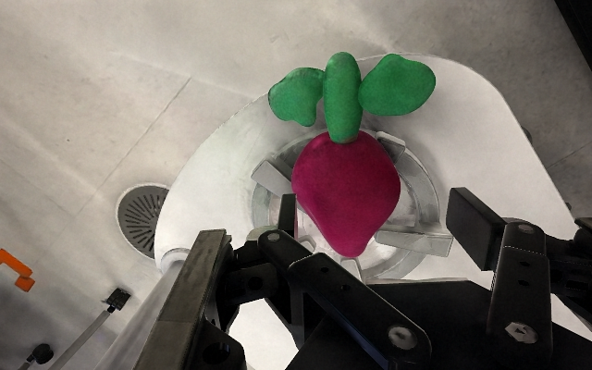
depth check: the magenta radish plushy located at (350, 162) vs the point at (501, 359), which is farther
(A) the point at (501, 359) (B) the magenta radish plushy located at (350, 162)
(B) the magenta radish plushy located at (350, 162)
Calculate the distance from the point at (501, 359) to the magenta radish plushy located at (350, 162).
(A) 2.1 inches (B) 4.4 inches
(B) 4.4 inches
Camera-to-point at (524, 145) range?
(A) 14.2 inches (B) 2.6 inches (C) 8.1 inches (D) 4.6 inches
(C) 8.1 inches
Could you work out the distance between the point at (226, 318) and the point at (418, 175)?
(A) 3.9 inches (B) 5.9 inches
(B) 5.9 inches
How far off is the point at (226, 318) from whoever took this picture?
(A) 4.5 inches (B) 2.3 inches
(A) 4.5 inches
